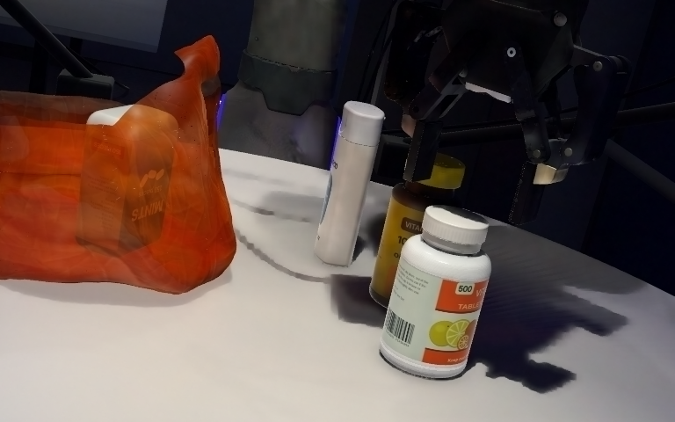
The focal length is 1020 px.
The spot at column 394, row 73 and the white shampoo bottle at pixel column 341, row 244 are 18.5 centimetres apart.
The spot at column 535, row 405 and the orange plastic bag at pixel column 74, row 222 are 29.4 centimetres apart.
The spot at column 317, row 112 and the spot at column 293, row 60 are 7.3 centimetres apart.
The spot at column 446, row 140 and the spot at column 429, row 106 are 93.4 centimetres apart.
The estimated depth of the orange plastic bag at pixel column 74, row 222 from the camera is 58.6 centimetres.
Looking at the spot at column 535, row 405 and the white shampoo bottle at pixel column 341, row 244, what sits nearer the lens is the spot at column 535, row 405.
